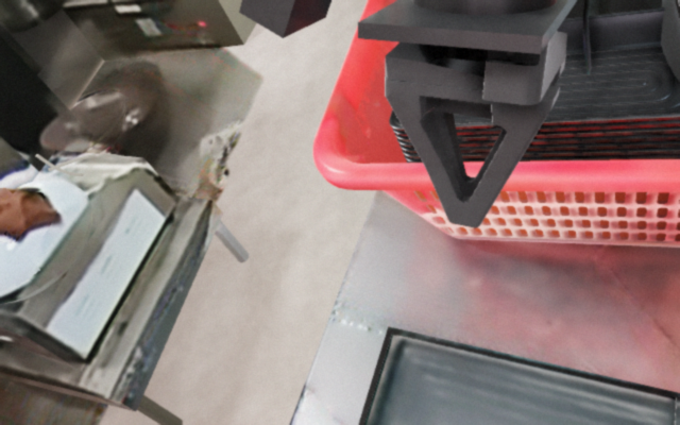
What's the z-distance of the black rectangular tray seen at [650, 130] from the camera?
around 0.370 meters

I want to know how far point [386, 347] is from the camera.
around 0.428 meters

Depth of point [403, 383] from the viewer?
around 0.412 meters

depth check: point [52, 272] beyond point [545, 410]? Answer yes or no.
yes

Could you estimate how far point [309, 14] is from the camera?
around 0.287 meters

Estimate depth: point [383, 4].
around 0.551 meters

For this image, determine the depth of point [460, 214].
around 0.290 meters

